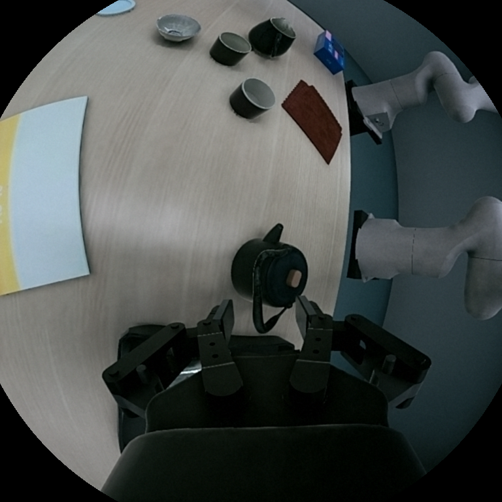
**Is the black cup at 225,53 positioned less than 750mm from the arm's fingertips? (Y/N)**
Y

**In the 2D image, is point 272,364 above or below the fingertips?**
Below

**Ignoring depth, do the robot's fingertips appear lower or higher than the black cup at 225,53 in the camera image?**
Lower

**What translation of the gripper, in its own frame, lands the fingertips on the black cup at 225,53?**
Left by 53mm, up by 337mm and forward by 84mm

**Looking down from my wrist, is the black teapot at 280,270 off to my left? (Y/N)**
N

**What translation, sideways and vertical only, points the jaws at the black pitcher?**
Right by 9mm and up by 422mm

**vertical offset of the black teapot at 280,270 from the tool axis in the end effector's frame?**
Up by 14mm

